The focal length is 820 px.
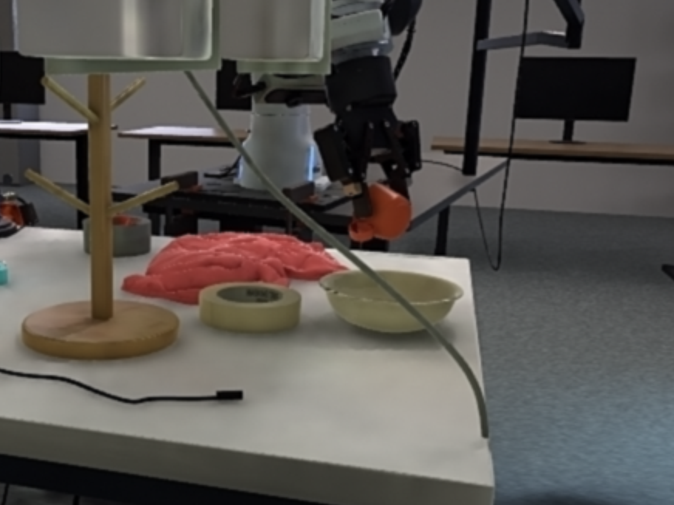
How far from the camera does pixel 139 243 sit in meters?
1.205

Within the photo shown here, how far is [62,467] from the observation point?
0.730 metres

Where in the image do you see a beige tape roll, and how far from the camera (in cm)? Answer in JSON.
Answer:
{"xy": [243, 317], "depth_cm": 86.0}

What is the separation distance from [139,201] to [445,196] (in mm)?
986

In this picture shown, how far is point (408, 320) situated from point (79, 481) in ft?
1.204

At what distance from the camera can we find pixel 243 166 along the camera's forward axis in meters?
1.607

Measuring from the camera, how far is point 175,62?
60.3 cm

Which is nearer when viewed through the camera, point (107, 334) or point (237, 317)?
point (107, 334)

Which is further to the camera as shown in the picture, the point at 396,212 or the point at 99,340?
the point at 396,212

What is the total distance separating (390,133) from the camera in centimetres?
93.5

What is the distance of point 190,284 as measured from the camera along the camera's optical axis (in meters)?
0.993

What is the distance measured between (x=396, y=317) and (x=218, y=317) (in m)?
0.185

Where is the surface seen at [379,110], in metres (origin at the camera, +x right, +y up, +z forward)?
(0.043, 0.157, 0.938)

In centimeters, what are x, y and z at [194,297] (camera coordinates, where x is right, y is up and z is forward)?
(-17.1, -5.3, 96.5)

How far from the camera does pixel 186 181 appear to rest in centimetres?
149.2

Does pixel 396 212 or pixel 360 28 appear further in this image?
pixel 396 212

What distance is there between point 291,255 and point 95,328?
0.403 m

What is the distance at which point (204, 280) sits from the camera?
1.001 meters

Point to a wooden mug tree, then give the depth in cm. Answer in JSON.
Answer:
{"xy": [158, 331], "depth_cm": 79.4}
